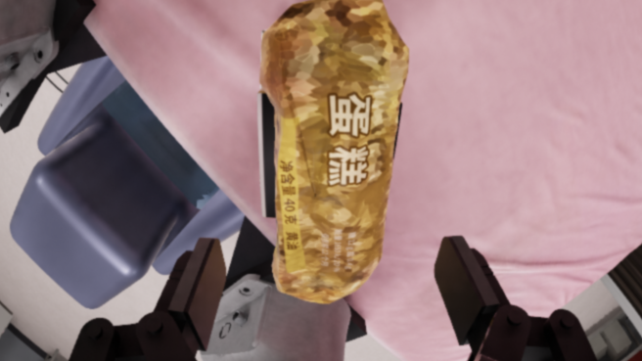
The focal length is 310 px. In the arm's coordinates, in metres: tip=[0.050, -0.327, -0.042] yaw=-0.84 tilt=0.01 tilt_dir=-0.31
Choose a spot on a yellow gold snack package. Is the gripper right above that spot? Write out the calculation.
Yellow gold snack package: pixel (329, 251)
Where the gripper would land: (327, 191)
Gap right in the image: about 0.002 m
Gap up in the image: about -0.044 m
Image right, in the arm's axes = (cos(yaw), sin(yaw)) = (cos(-0.84), sin(-0.84)) = (0.667, -0.745)
Image up, in the arm's axes = (-sin(yaw), cos(yaw)) = (0.745, 0.667)
Move = gap right * image right + gap up * image up = 0.002 * (0.667, -0.745) + (-0.044) * (0.745, 0.667) = (-0.031, -0.031) m
Target = tip + move = (0.050, -0.327) + (-0.031, -0.031) = (0.019, -0.358) m
Length of the move = sqrt((-0.031)^2 + (-0.031)^2) = 0.044 m
Lined up (within 0.02 m)? 0.044 >= 0.02, so no
